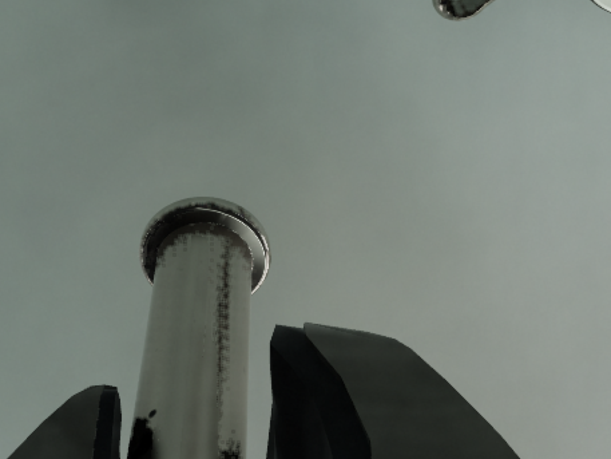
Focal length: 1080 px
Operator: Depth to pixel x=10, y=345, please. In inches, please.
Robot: 10.2
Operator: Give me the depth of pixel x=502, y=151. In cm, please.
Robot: 23.3
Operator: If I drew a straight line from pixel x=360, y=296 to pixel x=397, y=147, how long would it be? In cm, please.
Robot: 4.1
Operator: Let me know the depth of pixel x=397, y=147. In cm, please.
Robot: 23.1
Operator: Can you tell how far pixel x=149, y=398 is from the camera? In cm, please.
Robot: 12.0
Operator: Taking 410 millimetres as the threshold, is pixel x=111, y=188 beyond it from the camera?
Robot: Nope
